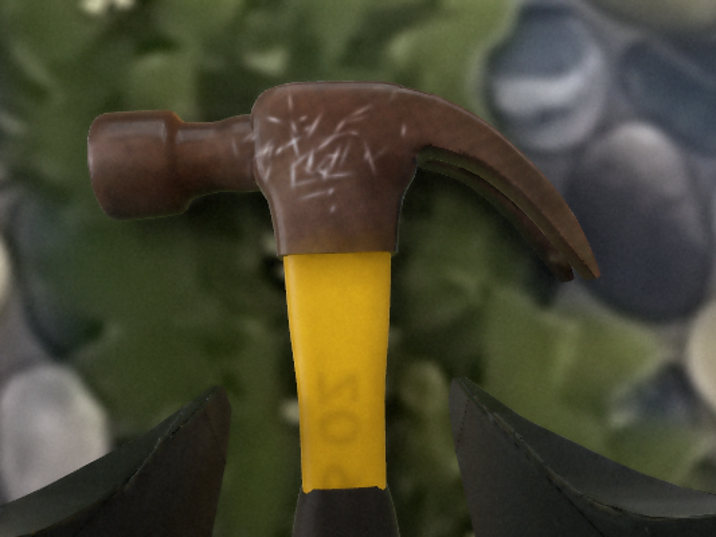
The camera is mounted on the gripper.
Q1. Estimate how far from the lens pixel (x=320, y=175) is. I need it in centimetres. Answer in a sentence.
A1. In this image, the depth of pixel (x=320, y=175) is roughly 14.6 cm.

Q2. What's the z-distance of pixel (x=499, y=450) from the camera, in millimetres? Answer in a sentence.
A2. From the lens, pixel (x=499, y=450) is about 105 mm away.

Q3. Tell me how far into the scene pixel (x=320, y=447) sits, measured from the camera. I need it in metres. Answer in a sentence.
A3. Pixel (x=320, y=447) has a depth from the camera of 0.146 m.

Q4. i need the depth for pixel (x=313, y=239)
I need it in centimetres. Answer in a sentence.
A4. Measured from the camera, pixel (x=313, y=239) is 14.6 cm away.

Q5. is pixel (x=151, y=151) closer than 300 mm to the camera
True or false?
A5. true

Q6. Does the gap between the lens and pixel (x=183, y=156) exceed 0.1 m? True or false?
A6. true

